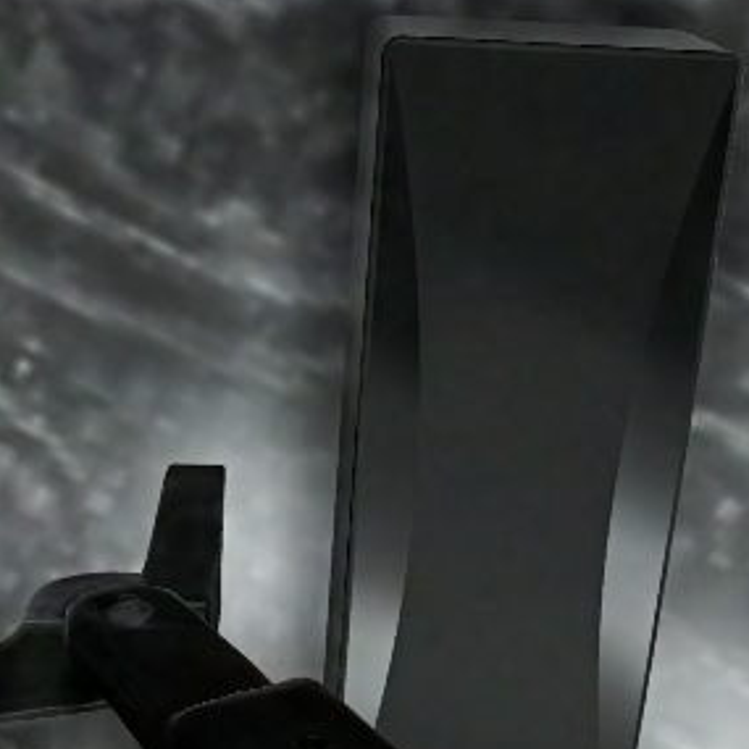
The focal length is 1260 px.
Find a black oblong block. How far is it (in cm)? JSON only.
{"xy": [561, 545], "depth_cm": 16.8}
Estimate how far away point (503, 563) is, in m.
0.169
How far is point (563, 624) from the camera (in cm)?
17.2
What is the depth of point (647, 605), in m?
0.170
